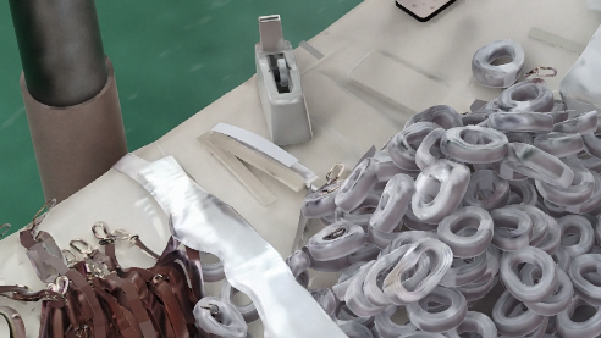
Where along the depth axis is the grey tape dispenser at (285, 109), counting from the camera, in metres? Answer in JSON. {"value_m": 4.22}
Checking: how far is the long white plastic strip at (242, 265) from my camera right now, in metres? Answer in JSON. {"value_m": 3.99}
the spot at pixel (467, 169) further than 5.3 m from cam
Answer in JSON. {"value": false}
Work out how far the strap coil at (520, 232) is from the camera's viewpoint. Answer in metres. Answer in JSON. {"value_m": 3.85}
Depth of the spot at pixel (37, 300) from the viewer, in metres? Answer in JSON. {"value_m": 4.04}
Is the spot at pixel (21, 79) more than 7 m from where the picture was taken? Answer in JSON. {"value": false}
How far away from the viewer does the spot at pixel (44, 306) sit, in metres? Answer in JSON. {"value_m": 4.00}
